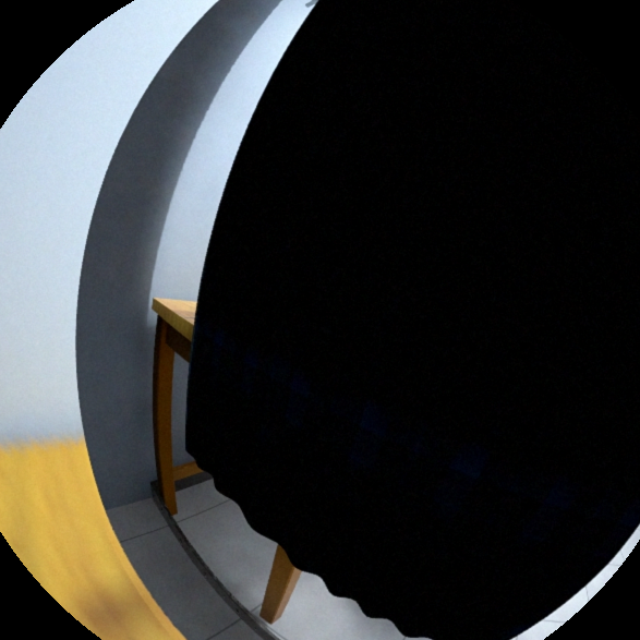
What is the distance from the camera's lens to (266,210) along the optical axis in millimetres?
306

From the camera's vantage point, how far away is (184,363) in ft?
2.422

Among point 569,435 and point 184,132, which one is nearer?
point 569,435

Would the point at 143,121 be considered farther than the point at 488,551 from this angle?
Yes

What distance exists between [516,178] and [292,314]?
0.234 metres

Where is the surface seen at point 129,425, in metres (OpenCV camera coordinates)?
(-0.577, 0.311, 0.596)

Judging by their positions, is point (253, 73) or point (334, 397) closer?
point (334, 397)

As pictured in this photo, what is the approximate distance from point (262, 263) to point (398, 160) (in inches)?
7.41

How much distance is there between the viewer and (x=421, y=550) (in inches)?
5.83

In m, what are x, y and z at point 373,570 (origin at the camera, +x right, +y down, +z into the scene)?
(0.054, 0.254, 0.175)

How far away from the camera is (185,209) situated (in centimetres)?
62.3

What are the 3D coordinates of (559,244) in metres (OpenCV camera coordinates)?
(0.161, -0.053, 0.119)

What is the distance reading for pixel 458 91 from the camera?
165mm

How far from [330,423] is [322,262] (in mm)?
146

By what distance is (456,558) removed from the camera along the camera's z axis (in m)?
0.129

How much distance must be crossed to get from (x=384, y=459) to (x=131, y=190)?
742mm

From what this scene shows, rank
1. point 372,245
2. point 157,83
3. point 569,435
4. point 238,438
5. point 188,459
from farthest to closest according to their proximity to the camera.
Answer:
point 188,459, point 157,83, point 238,438, point 372,245, point 569,435

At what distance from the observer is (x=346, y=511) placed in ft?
0.659

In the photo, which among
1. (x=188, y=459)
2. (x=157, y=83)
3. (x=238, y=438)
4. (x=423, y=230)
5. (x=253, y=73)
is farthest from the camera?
(x=188, y=459)

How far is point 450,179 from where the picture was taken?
17.5 centimetres

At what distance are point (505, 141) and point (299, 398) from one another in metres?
0.301

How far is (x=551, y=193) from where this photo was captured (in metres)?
0.117

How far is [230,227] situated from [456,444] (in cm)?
37.3
